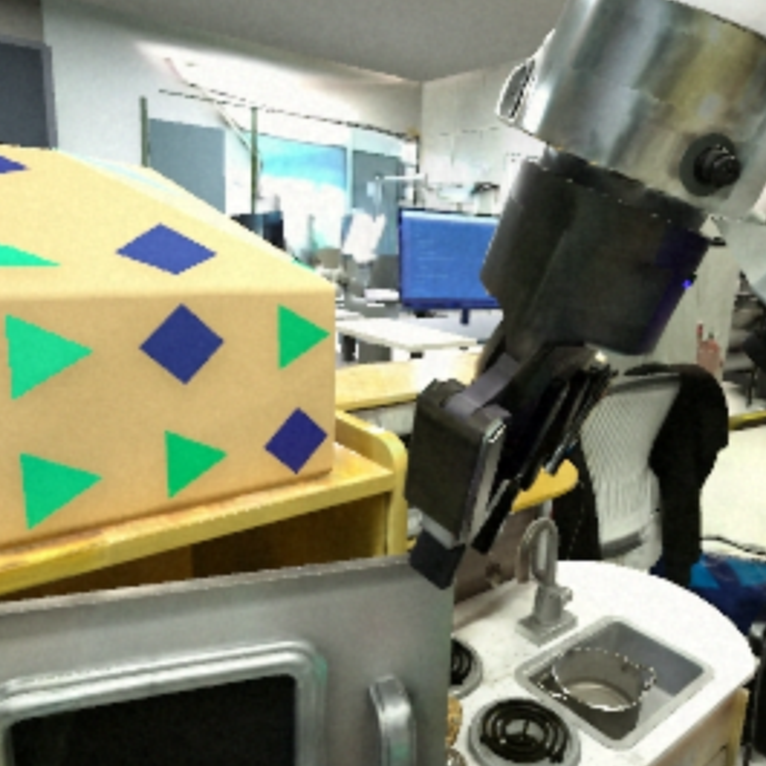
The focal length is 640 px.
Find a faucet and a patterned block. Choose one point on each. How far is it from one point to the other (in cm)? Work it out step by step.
Faucet: at (550, 544), depth ≈ 96.4 cm
Patterned block: at (62, 351), depth ≈ 28.2 cm
Difference in the image plane ≈ 41.3 cm
Depth difference = 96.4 - 28.2 = 68.2 cm
Straight-line distance = sqrt(difference in the image plane^2 + depth difference^2) = sqrt(41.3^2 + 68.2^2) = 79.7 cm
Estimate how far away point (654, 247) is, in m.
0.205
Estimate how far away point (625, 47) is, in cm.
18.3
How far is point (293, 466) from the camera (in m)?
0.370
